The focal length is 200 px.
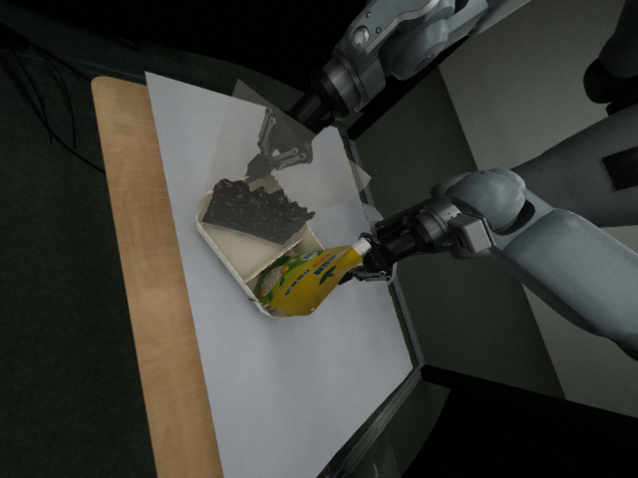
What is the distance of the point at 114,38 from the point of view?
89.4cm

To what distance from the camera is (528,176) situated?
481 mm

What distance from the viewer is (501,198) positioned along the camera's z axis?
272mm

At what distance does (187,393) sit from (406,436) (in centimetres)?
162.3

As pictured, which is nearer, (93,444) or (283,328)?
(283,328)

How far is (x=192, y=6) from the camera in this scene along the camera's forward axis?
0.920 m

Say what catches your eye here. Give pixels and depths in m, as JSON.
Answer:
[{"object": "cream divided bin", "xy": [240, 256], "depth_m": 0.372}, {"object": "yellow spouted pouch", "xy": [309, 271], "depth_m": 0.311}]

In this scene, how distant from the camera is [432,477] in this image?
45.22 inches

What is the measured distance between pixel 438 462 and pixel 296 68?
8.905 feet

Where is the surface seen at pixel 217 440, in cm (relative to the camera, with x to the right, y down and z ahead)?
(-15.2, 30.4, 29.8)

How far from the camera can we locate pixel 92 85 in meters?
0.333

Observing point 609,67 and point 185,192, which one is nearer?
point 185,192

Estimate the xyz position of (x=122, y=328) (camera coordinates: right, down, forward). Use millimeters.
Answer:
(-684, 310, 688)

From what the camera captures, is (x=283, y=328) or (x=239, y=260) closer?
(x=239, y=260)

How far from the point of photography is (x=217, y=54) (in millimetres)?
1156

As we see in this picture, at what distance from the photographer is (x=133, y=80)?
879 mm

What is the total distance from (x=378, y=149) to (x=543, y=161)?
1.688 m

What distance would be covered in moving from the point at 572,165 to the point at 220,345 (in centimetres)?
79.0
